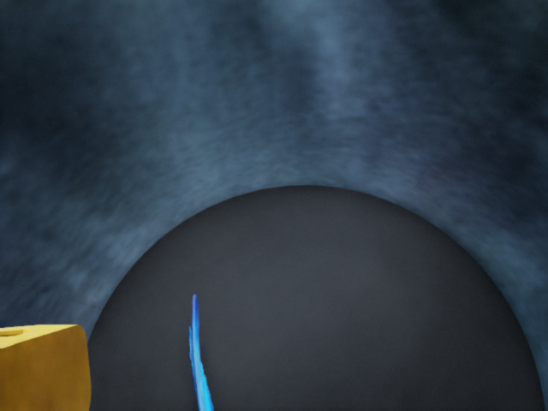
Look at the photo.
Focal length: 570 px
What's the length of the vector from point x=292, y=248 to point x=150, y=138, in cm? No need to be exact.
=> 12
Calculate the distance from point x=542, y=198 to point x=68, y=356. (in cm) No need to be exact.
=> 23
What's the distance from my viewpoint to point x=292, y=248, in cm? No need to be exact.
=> 33
